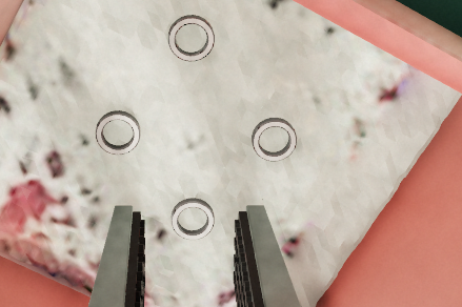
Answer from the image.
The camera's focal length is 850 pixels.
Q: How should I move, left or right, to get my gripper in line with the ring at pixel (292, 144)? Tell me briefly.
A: Right, as far as I can tell.
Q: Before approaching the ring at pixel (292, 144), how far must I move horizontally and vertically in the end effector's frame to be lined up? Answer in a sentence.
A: Move the gripper 0.025 m right and 0.025 m up.
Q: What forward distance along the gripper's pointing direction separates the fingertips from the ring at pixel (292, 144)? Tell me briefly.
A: Estimated 0.009 m.
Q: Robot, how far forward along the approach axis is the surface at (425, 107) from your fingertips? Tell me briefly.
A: 0.012 m forward.
